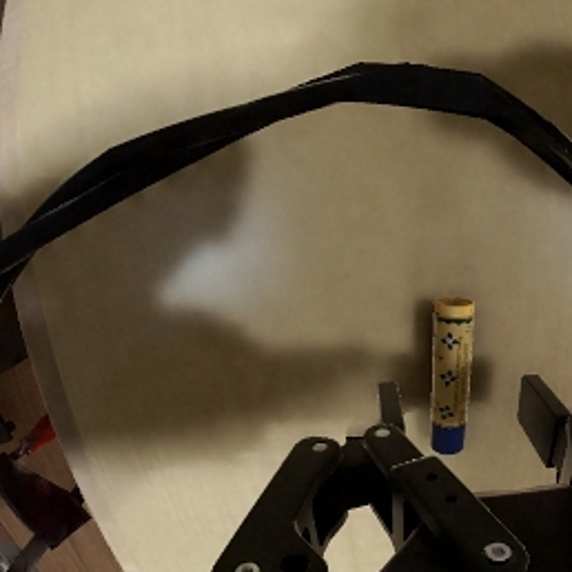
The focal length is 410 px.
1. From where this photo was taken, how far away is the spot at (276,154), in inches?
The depth is 6.5 inches.
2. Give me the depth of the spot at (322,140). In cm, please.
Maybe 16.0 centimetres.
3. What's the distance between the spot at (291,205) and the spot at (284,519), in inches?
Best guess: 4.7 inches.
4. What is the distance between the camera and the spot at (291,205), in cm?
Close to 16.7 centimetres.
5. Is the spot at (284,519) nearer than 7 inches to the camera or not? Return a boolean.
True
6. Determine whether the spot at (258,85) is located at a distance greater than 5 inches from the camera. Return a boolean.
True
